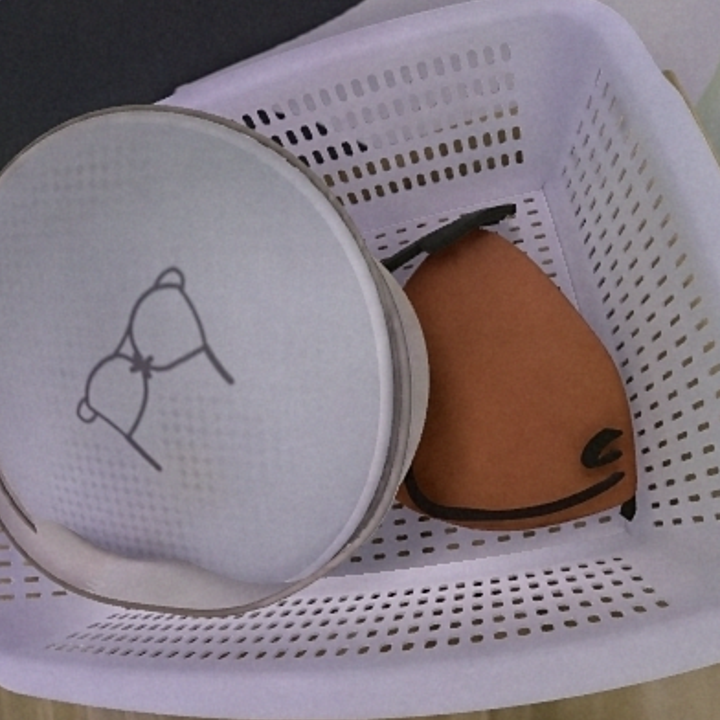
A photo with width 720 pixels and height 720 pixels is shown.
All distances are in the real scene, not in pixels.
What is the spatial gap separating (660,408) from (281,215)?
163 mm

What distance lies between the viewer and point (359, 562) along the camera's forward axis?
0.266m

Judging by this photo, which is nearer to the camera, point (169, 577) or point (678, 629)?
point (678, 629)

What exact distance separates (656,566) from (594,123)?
0.612 ft

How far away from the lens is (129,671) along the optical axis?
178mm

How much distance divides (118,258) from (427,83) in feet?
0.533

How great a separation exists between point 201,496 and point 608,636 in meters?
0.133

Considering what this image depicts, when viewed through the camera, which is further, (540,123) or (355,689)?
(540,123)

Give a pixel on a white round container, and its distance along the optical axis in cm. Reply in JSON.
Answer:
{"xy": [157, 259], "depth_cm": 15.8}

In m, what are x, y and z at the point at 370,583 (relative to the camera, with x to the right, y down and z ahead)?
(0.005, 0.105, 0.258)

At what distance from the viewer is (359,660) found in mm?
167

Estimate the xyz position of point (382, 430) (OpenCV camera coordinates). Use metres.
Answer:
(0.007, 0.020, 0.166)

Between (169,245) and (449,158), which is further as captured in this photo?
(449,158)

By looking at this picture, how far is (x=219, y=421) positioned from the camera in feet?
0.553

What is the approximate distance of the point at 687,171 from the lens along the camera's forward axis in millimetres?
173

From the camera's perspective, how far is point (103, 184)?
0.154 m

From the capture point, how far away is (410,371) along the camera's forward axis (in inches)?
6.35

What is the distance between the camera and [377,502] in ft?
0.578
